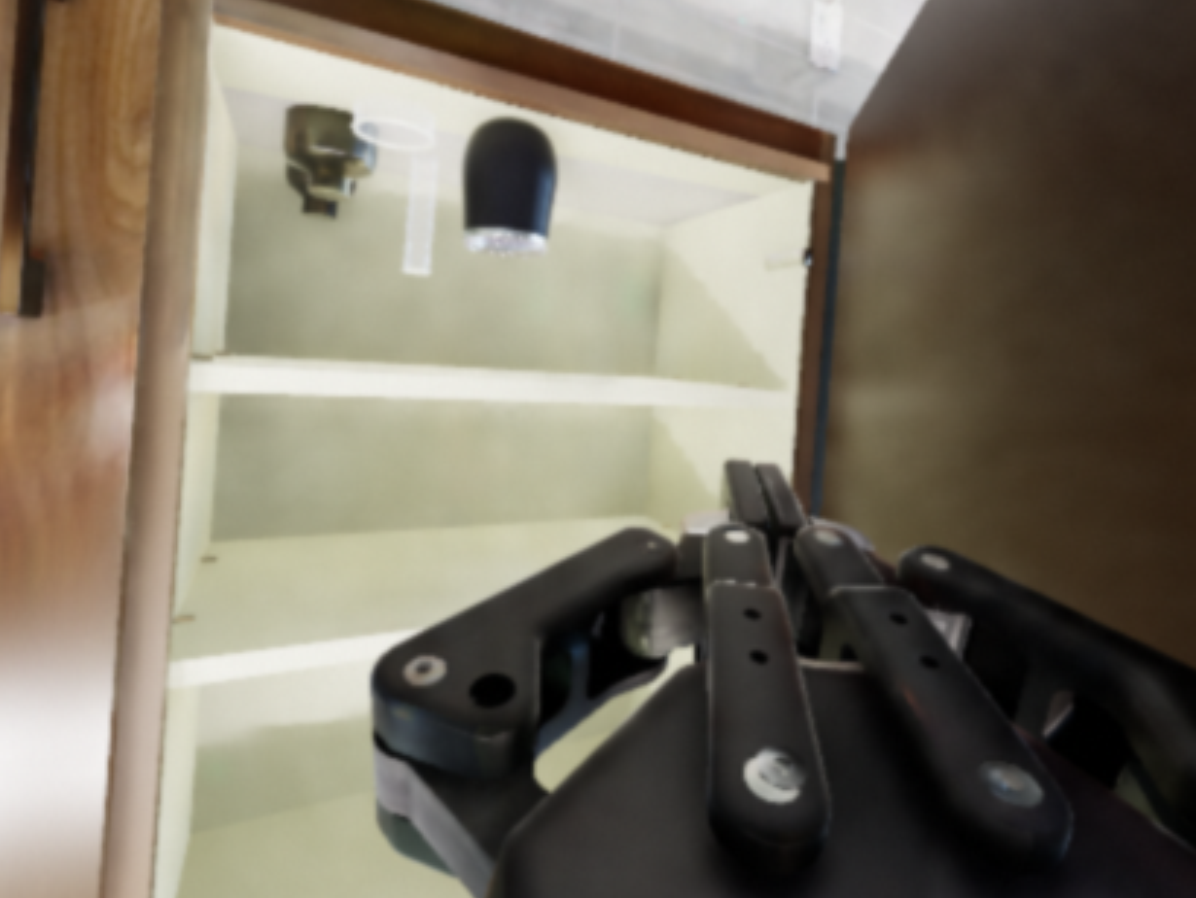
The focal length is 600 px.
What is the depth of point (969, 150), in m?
0.335
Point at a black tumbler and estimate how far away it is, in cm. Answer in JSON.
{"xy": [491, 179], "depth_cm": 52.8}
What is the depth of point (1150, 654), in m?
0.091
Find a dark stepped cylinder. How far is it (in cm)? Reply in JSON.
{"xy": [316, 141], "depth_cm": 54.9}
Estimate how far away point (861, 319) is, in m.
0.542
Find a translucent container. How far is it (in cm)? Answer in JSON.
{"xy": [377, 126], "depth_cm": 57.3}
